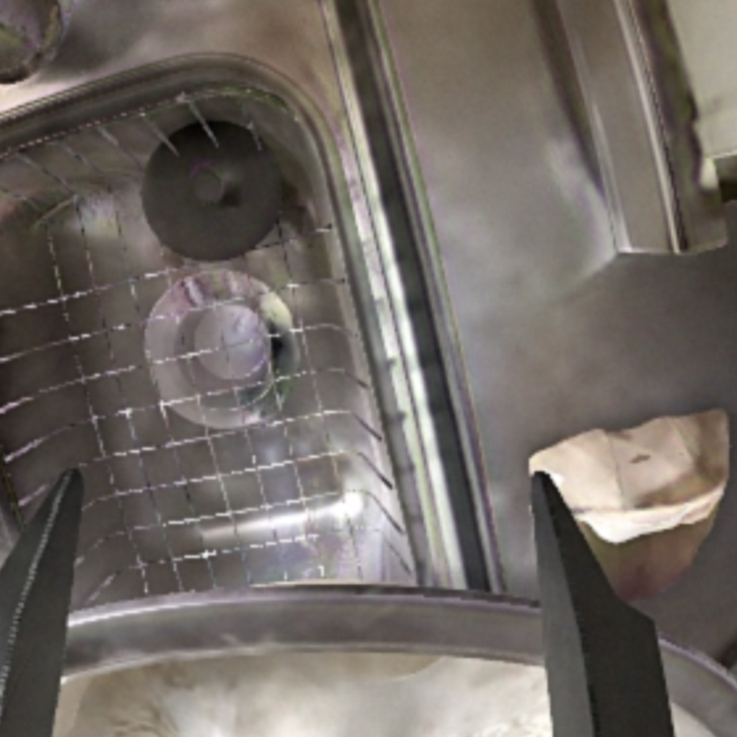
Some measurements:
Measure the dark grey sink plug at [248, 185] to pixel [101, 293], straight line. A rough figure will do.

16 centimetres

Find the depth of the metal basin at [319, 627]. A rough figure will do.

16 centimetres

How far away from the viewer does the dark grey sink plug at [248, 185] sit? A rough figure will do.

32 centimetres

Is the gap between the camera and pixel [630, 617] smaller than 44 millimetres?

No

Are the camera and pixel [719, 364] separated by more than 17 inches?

No

